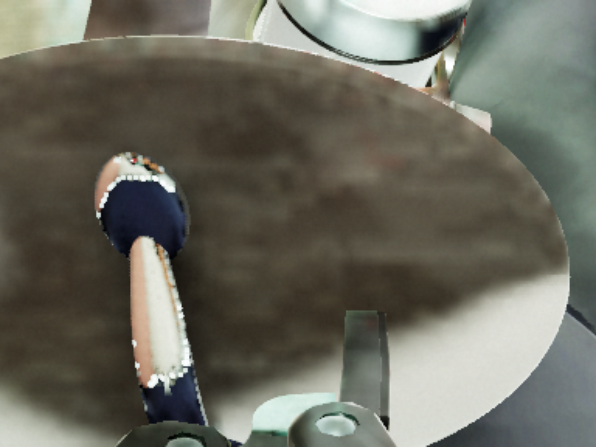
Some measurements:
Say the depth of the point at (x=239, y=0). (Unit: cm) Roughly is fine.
Depth: 23 cm.
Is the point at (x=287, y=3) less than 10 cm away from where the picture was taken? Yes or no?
No
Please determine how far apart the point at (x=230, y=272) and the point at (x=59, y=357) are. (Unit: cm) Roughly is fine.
Around 5 cm.
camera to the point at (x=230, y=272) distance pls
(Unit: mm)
The point at (x=230, y=272) sits about 209 mm away.
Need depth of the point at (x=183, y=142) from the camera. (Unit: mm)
184 mm or so.
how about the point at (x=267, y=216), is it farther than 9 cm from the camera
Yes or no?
Yes
